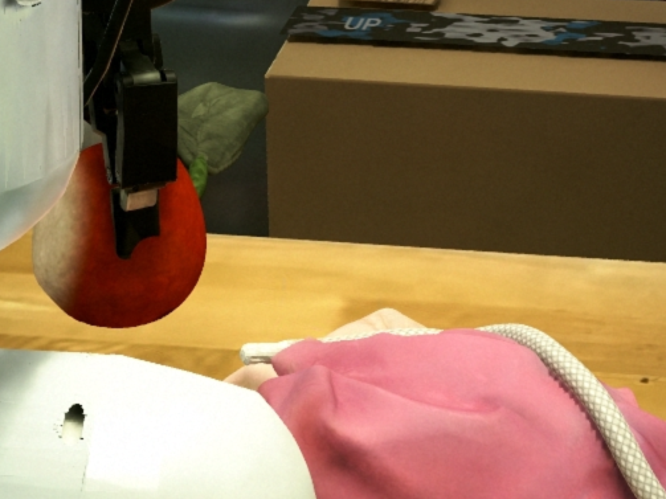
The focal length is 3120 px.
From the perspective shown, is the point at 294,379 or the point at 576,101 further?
the point at 576,101

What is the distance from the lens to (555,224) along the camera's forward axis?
2.29 meters

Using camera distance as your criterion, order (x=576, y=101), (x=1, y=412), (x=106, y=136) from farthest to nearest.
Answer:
(x=576, y=101) → (x=106, y=136) → (x=1, y=412)

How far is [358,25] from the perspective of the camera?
93.18 inches

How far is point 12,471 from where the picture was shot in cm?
91.6

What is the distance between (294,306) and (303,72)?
0.51m

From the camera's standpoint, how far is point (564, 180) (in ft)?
7.45

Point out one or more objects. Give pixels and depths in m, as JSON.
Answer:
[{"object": "white rope", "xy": [642, 482], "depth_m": 1.502}]

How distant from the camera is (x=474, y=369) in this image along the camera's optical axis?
1524 mm

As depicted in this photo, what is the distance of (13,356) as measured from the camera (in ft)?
3.13

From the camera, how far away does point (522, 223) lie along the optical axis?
2.29 m

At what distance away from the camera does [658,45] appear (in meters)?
2.31

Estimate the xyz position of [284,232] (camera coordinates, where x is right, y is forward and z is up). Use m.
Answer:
(-0.037, 2.335, 0.013)

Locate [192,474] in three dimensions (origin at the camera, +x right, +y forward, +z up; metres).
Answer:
(-0.041, 0.917, -0.066)

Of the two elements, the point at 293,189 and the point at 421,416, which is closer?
the point at 421,416

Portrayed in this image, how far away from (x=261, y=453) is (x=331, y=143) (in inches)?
54.15

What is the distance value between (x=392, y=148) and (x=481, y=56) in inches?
3.93

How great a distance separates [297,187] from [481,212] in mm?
139
